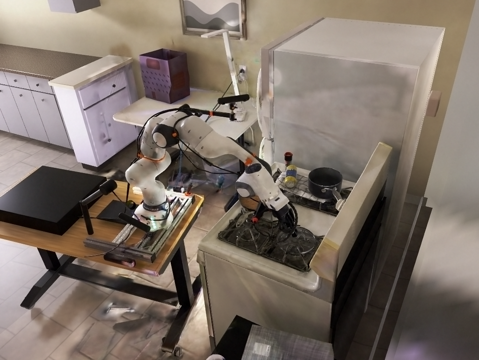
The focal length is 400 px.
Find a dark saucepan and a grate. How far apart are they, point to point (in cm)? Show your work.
Dark saucepan: pixel (317, 181), depth ~ 204.3 cm
Grate: pixel (242, 211), depth ~ 193.3 cm
Difference in the image plane ~ 41.3 cm
Depth difference = 204.3 - 193.3 = 11.0 cm
Straight-line distance = sqrt(difference in the image plane**2 + depth difference**2) = sqrt(41.3**2 + 11.0**2) = 42.7 cm
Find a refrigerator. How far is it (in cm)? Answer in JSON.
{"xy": [267, 127], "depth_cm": 223.0}
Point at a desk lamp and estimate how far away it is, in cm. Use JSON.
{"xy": [232, 71], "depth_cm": 289.7}
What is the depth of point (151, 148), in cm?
177.5
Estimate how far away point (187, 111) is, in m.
1.721
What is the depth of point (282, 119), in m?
2.156
